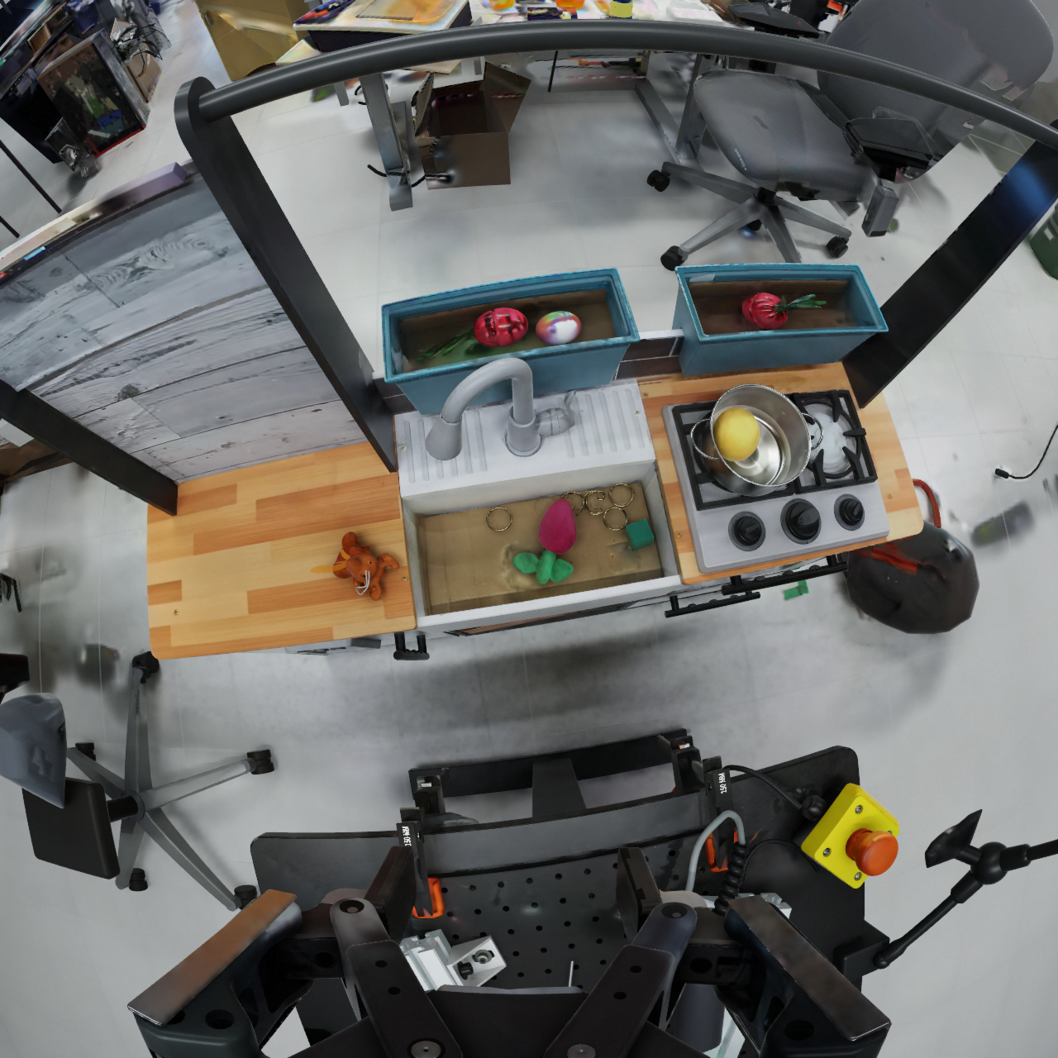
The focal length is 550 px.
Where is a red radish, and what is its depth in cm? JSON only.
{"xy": [758, 305], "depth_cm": 54.9}
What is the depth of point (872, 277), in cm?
143.3
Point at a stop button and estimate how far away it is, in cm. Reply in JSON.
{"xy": [861, 847], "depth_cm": 33.9}
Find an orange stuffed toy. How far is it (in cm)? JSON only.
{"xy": [372, 572], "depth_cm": 61.3}
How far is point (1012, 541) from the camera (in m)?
1.218
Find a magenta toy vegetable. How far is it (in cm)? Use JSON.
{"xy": [559, 529], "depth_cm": 70.7}
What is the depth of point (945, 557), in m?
1.056
